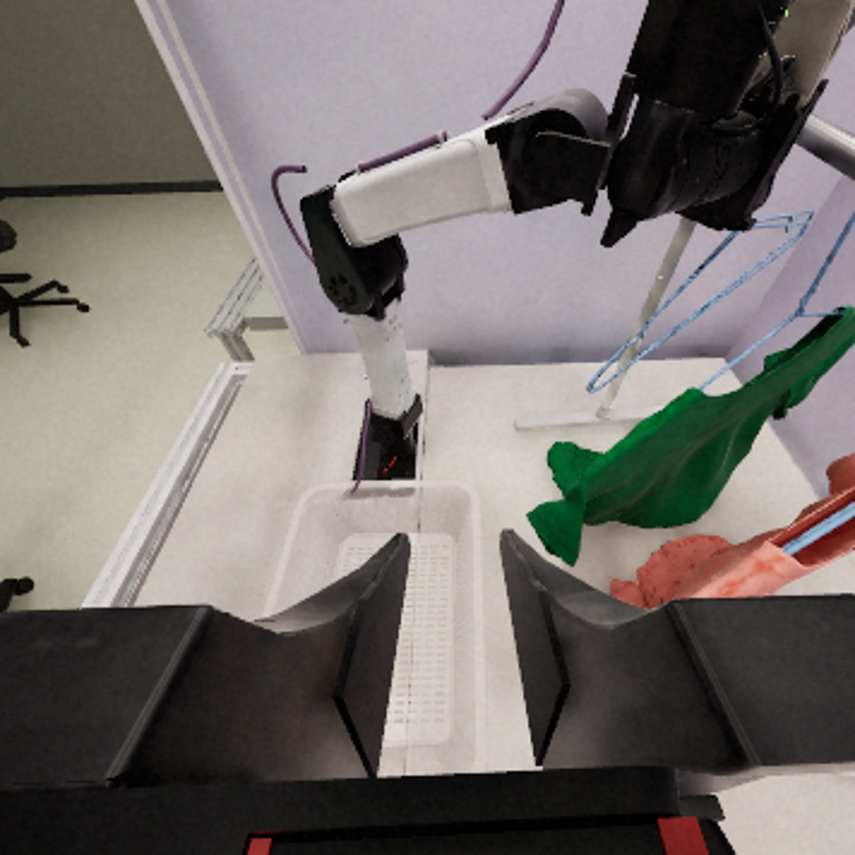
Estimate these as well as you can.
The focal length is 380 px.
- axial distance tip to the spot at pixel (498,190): 25.6 cm
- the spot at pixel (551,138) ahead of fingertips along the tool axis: 22.8 cm
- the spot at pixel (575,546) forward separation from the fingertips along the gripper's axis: 13.1 cm
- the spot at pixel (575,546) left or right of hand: right
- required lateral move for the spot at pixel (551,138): right
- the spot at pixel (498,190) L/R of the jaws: right
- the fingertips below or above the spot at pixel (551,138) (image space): below
